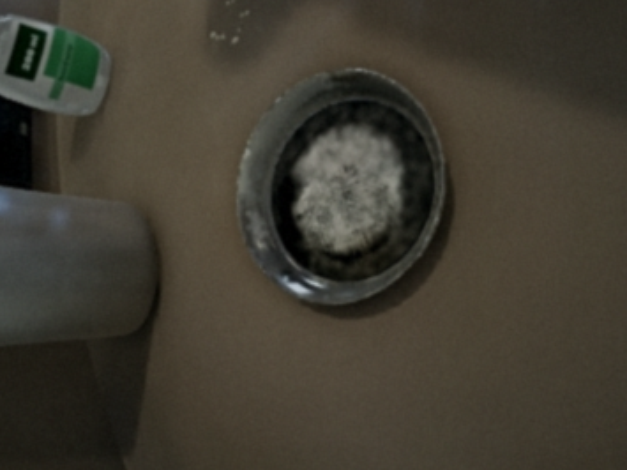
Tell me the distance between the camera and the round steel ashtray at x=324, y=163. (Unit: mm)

Depth: 185 mm.

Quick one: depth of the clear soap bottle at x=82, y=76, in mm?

That's 283 mm.

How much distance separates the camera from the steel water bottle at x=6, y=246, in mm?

That's 167 mm.

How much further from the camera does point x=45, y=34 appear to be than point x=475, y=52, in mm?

99 mm farther.

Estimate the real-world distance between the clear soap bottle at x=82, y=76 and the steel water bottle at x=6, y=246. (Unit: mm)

I get 175 mm.

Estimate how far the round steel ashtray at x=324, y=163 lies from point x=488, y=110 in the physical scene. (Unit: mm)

My estimate is 74 mm.

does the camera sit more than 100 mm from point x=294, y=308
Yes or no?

yes

